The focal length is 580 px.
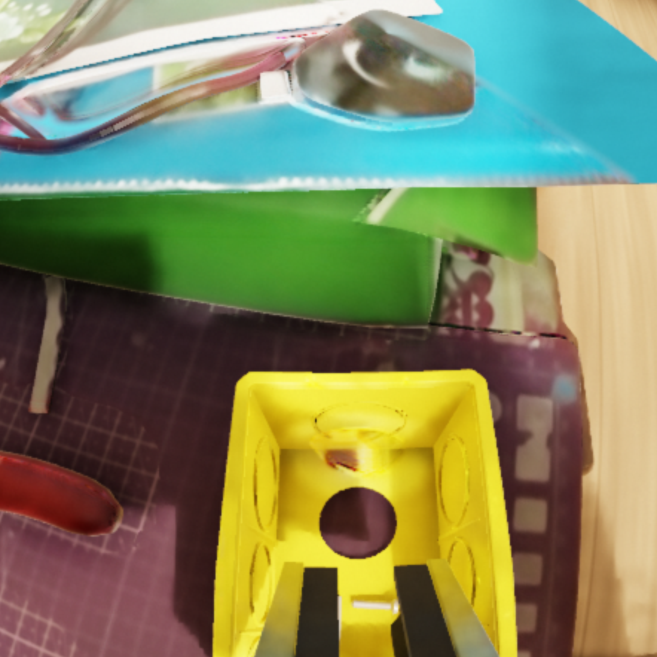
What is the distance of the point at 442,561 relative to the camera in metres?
0.123

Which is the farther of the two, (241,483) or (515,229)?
(515,229)

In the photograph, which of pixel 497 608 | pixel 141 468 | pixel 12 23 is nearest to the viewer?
pixel 497 608

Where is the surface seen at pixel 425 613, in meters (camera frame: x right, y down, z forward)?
(0.018, 0.057, 0.104)

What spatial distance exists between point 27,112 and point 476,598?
0.708ft

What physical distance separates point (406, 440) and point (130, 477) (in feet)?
0.293

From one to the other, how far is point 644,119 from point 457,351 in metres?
0.112

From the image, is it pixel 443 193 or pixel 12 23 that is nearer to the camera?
pixel 443 193

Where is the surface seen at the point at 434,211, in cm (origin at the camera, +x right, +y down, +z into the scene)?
(3.2, -3.4, 16.6)

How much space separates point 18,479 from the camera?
153 mm

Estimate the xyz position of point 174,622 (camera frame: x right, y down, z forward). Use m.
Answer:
(-0.045, 0.091, 0.156)

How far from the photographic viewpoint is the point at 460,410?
156 mm

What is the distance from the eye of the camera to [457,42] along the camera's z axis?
0.178m

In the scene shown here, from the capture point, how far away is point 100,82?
19.2cm

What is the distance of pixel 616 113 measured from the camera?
18.3 centimetres

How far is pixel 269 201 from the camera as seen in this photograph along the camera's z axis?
172 mm

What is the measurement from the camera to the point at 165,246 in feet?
0.570

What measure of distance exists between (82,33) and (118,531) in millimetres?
189

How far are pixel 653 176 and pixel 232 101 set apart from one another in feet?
0.485

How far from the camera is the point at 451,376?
146mm

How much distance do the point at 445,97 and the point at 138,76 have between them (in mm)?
115

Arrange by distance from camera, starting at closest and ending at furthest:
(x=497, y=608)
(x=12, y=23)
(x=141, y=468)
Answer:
(x=497, y=608) < (x=141, y=468) < (x=12, y=23)

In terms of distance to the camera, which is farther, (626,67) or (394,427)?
(626,67)
